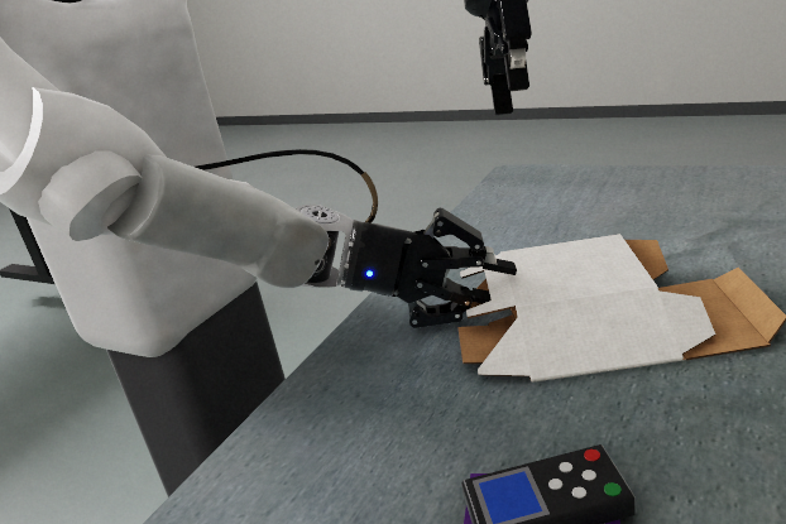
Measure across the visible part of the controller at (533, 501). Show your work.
Real size ≈ 11.4 cm
Endpoints: (471, 518), (622, 477)
Size in the image = √((622 - 471)² + (518 - 477)²) = 156 px
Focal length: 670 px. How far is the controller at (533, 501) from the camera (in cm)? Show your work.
Depth = focal length × real size / size in the image = 670 × 11.4 / 156 = 49.0 cm
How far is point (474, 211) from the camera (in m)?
1.042
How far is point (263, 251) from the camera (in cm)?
58.6
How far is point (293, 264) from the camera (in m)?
0.620
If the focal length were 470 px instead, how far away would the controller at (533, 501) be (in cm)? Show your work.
Depth = focal length × real size / size in the image = 470 × 11.4 / 156 = 34.3 cm
